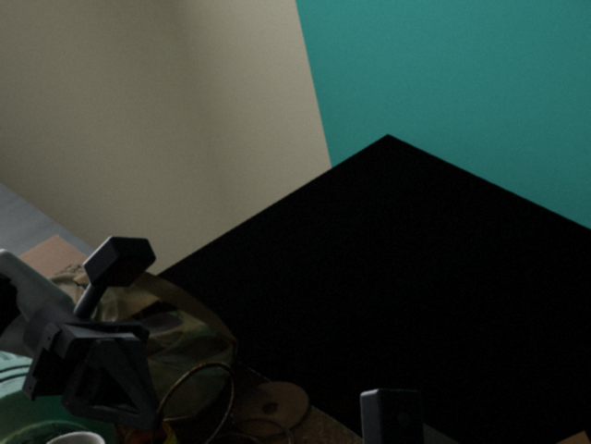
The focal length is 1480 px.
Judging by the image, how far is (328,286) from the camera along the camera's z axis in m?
2.102

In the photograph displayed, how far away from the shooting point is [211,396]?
1632mm

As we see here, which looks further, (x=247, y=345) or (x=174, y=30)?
(x=174, y=30)

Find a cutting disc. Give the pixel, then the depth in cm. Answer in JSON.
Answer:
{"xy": [258, 398], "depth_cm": 162.3}

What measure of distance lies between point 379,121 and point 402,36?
0.210m

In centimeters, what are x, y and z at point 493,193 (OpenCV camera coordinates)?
(29.4, -4.2, 220.8)

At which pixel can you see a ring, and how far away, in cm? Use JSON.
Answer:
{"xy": [213, 364], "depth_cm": 117.1}

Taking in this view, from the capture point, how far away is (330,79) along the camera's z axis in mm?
2463

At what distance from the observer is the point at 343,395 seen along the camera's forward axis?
190.7 centimetres

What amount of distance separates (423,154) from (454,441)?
0.686 m

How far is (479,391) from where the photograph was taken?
1862mm

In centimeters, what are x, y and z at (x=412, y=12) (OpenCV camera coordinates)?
(17.1, -30.7, 217.7)

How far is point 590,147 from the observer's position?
199.9 centimetres

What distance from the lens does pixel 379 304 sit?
2045mm

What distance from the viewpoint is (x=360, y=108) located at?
2.432m

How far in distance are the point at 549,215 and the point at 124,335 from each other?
3.508 ft

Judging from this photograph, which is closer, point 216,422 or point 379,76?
point 216,422

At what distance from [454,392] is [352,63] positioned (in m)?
0.703

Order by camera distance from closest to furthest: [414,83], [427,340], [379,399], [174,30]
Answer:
[379,399] → [427,340] → [414,83] → [174,30]
